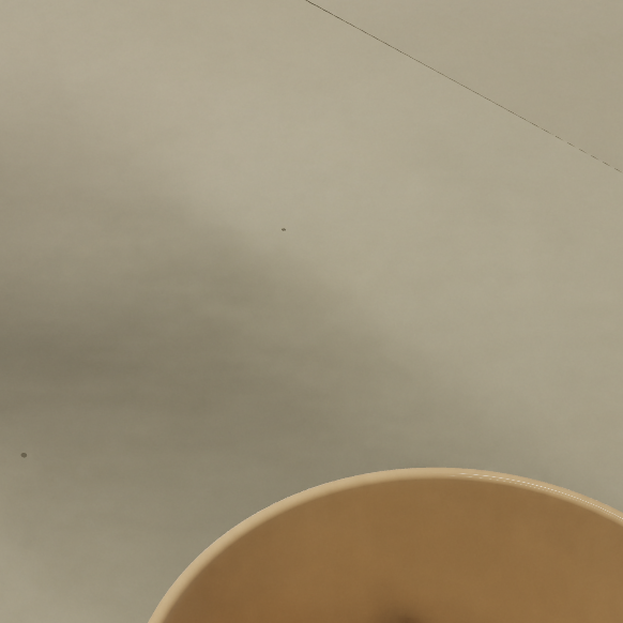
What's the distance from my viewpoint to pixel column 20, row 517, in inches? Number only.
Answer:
11.1
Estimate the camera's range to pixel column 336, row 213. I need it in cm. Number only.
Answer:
37.0
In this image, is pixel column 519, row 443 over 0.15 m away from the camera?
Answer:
Yes.
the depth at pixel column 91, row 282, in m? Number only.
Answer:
0.349
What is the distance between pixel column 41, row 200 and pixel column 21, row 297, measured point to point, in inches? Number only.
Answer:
1.8
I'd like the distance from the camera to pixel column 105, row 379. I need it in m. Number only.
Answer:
0.318
